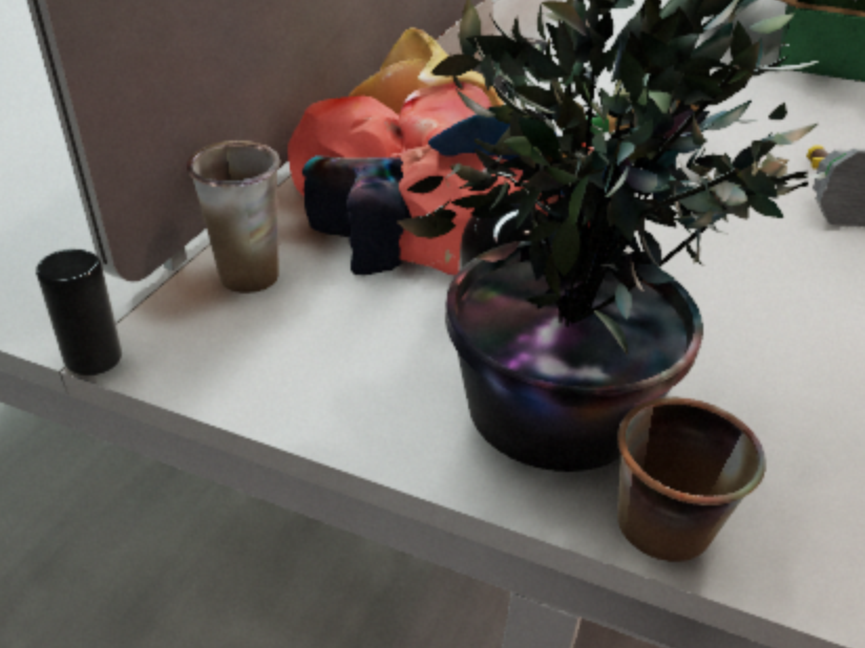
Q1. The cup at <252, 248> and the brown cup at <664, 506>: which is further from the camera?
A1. the cup

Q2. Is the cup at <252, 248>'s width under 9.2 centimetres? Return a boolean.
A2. true

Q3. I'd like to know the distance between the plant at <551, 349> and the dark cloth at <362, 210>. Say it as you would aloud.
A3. twenty-four centimetres

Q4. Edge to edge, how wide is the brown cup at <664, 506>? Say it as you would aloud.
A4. eight centimetres

